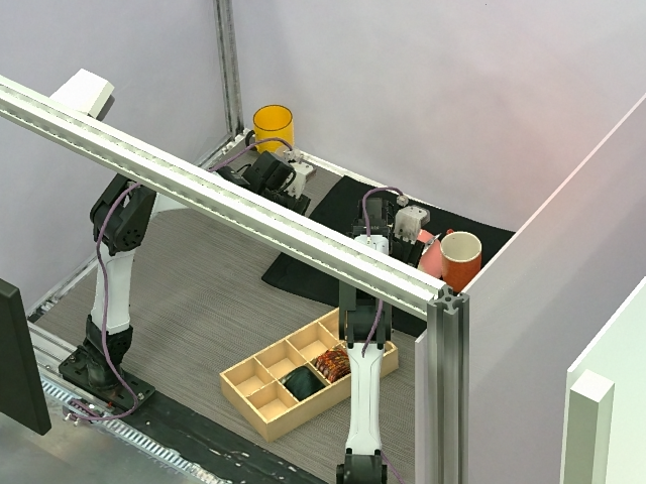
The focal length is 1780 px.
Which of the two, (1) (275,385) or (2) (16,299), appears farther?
(1) (275,385)

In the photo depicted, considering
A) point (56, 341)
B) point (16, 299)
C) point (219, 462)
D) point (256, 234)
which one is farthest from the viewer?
point (56, 341)

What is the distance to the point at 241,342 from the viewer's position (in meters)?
3.544

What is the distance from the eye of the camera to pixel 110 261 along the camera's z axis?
325.0 centimetres

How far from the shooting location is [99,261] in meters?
3.246

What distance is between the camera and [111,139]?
8.148ft

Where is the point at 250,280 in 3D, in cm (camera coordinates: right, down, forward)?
(-14.9, 8.0, 366.8)

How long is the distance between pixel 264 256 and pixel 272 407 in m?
0.424

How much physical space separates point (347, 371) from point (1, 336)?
867 mm

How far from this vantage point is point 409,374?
345.9 cm

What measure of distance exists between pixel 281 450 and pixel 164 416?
0.795 ft

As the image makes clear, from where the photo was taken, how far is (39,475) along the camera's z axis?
3.320m

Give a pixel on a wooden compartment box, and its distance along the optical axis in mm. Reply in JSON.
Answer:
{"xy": [272, 416], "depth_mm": 3391}

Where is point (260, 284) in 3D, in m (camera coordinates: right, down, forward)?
(-0.127, 0.088, 3.658)

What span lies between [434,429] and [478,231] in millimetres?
1406

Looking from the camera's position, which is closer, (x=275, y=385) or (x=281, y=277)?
(x=275, y=385)

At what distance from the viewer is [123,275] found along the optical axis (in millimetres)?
3287

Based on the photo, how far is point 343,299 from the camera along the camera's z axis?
310.6cm

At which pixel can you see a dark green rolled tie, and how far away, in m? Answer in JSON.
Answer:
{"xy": [304, 378], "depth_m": 3.381}
